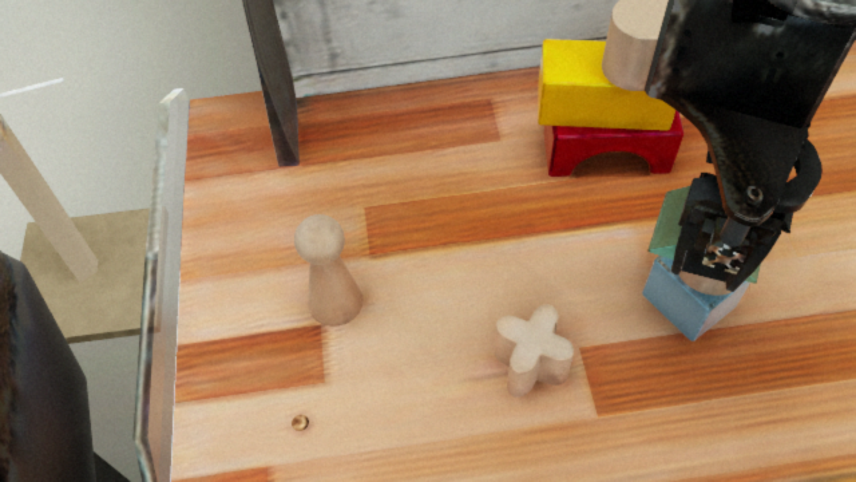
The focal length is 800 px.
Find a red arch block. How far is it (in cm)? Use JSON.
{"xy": [653, 145], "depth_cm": 37.4}
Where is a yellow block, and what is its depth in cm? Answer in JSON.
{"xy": [565, 93], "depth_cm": 35.3}
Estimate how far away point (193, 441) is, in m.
0.324
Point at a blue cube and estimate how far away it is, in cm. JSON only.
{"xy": [689, 311], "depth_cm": 32.9}
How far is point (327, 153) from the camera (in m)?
0.407
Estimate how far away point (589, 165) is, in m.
0.397
